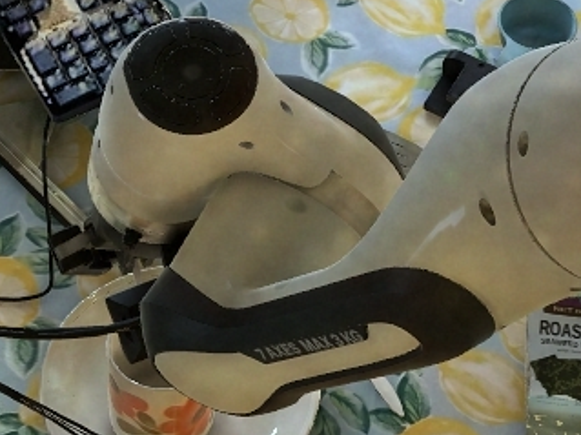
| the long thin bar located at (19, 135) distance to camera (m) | 1.57 |
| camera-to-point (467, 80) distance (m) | 1.58 |
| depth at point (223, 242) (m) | 0.97 |
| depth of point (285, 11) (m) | 1.68 |
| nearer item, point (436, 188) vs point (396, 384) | point (436, 188) |
